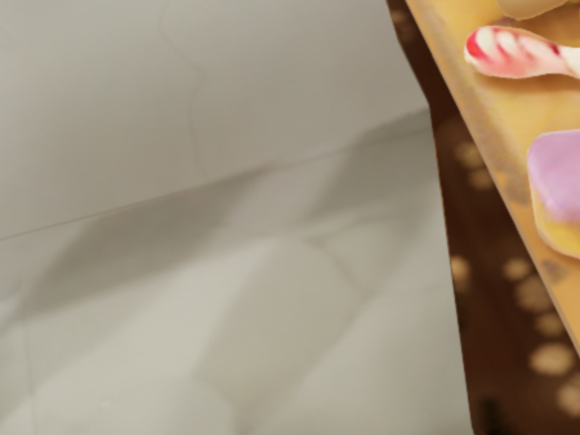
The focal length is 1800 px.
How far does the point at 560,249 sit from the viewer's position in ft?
3.241

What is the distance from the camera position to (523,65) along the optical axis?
106.4 centimetres

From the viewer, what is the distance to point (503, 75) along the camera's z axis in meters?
1.075

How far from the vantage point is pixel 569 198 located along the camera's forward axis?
3.219ft

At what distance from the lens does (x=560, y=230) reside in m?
0.977

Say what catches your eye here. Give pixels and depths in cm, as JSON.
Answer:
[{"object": "striped rattle", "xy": [509, 54], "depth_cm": 106.3}]

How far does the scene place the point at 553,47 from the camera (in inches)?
41.88

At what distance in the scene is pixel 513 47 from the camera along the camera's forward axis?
3.487 feet
